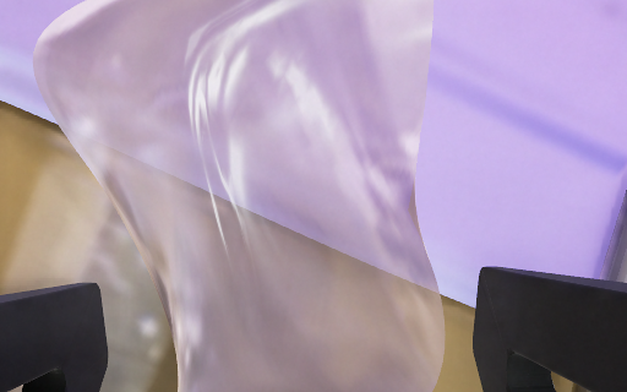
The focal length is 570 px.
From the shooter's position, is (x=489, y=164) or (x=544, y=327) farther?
(x=489, y=164)

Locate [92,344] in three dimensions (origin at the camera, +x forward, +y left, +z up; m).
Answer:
(0.084, 0.032, -0.022)

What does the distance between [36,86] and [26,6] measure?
13 millimetres

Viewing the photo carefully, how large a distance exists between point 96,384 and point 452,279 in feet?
0.211

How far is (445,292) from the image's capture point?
0.358ft

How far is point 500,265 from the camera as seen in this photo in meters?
0.108

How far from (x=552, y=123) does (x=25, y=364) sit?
0.293 feet

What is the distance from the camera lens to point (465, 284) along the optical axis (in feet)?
0.357

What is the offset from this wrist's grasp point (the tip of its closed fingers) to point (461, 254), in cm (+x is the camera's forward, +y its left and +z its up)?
(1.9, -3.2, 0.8)

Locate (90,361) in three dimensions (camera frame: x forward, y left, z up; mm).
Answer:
(83, 32, -24)

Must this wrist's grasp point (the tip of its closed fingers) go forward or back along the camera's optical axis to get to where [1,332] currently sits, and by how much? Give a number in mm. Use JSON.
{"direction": "back", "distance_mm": 28}

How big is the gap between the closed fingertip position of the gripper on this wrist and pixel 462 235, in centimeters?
3.8

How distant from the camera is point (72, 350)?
0.077m

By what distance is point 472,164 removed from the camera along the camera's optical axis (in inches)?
4.06

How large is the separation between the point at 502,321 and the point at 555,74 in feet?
0.158

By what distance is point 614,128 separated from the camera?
0.102 meters

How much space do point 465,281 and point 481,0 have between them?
1.99 inches

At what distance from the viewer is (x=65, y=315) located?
0.245 feet

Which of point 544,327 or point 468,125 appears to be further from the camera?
point 468,125

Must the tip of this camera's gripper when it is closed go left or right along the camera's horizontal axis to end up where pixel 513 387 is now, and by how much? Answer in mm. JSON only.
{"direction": "right", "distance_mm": 29}

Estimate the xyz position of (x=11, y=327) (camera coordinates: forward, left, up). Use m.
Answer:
(0.062, 0.033, -0.014)

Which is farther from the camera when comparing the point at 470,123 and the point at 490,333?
the point at 470,123

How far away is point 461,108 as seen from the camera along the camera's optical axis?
0.330 ft

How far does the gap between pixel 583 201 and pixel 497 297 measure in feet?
0.131

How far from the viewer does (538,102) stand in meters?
0.100
